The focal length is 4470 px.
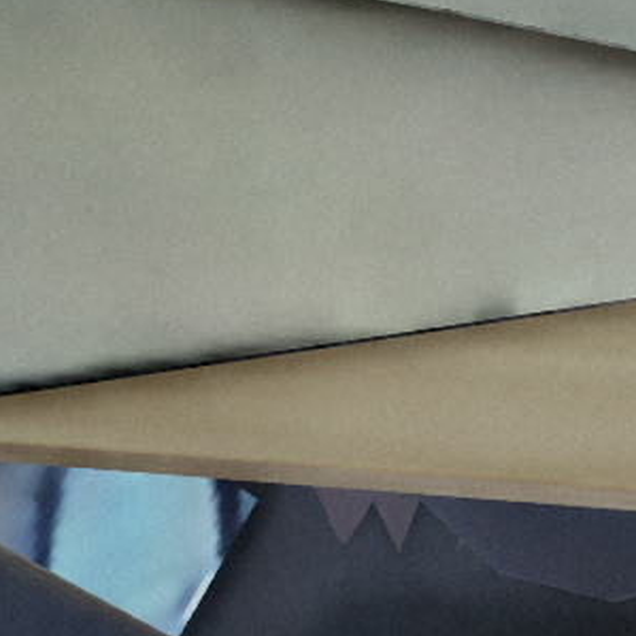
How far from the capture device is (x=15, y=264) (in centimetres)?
100.0

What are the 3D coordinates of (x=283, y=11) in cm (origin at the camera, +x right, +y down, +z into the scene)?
(-0.8, -6.8, 99.5)

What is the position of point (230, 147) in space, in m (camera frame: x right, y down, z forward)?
(-0.019, -0.038, 0.990)

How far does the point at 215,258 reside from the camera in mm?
985

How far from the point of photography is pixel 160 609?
5.596 feet

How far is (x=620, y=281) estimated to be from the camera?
95.2cm

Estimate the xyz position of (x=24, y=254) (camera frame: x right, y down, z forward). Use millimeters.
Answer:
(-66, -14, 1000)

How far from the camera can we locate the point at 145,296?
38.89 inches

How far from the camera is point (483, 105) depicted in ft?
3.19

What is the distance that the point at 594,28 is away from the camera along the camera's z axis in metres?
0.96

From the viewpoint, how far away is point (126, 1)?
1008 mm

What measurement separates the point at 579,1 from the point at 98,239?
0.398 ft

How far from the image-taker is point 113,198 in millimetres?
997

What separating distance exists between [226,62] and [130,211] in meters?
0.04
